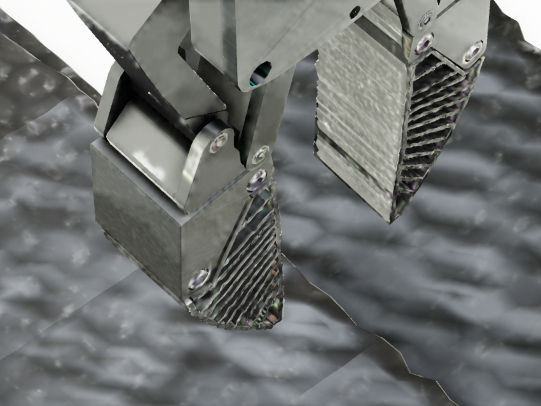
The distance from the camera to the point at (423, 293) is four hundred seventy-nine millimetres.
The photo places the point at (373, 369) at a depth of four hundred fifty-nine millimetres.
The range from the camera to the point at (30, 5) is five hundred thirty-one millimetres.
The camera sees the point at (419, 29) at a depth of three hundred ninety-three millimetres.
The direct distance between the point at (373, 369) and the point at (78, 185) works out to eighty-nine millimetres.
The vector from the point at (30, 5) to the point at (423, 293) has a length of one hundred thirty-seven millimetres.
